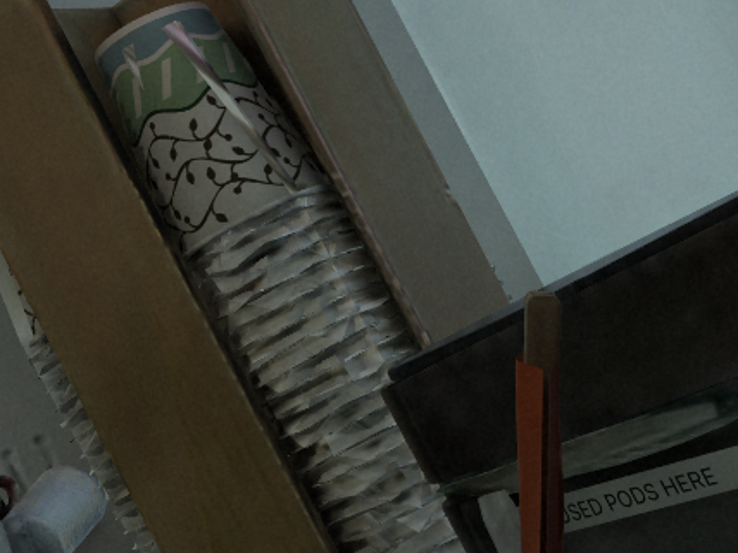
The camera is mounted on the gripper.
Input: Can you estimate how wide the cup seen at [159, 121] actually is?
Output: 70 mm
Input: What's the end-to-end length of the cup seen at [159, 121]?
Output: 111 mm
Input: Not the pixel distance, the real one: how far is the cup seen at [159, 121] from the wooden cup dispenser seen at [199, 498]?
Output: 181 mm
